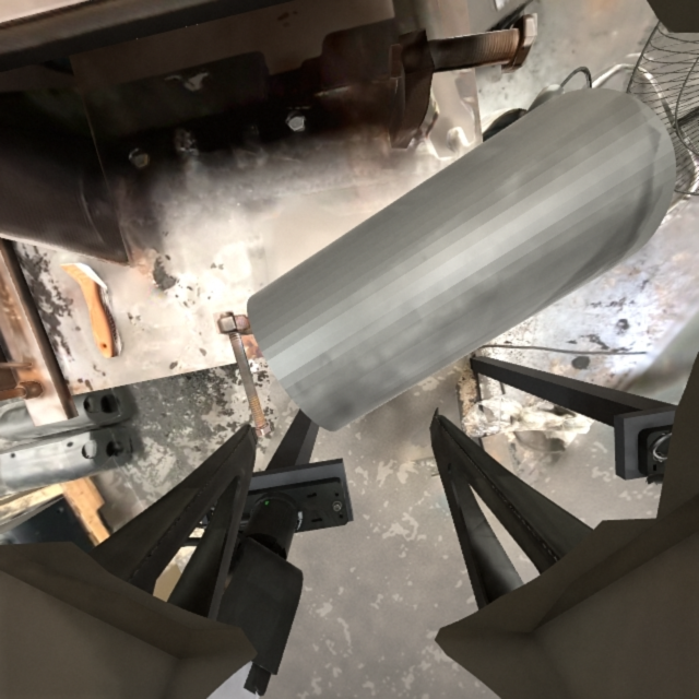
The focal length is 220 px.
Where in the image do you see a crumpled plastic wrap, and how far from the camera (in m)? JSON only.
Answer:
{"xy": [526, 421], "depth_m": 0.848}

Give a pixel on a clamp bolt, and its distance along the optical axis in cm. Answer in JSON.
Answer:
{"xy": [482, 45], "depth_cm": 19.4}

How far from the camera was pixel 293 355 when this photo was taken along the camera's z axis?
0.532ft

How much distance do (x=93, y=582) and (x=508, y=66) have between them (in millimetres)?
376

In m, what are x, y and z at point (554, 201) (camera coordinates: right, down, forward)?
(0.137, -0.099, 0.148)

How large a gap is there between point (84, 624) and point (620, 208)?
26.6 cm

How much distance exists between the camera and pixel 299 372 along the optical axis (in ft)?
0.536

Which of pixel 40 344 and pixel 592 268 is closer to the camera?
pixel 592 268

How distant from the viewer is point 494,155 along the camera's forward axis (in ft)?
0.538

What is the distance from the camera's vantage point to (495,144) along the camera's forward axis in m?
0.171

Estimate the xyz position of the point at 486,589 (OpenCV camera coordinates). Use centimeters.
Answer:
(4.4, 7.7, 7.1)

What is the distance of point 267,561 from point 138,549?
231mm

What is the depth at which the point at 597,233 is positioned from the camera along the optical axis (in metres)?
0.156

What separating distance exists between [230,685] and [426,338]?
0.285 meters

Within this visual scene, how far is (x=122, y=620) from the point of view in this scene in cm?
1.0

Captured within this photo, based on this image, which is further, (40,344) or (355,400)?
(40,344)

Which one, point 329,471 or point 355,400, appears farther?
point 329,471

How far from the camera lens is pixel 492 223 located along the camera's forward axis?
0.495 ft

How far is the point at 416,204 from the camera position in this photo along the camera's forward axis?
0.556ft
